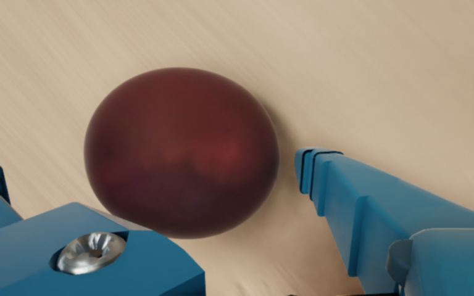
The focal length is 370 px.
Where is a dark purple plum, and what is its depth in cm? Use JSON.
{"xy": [200, 152], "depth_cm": 8.4}
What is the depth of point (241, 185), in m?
0.091
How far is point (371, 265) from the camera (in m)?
0.064
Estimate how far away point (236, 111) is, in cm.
9.1
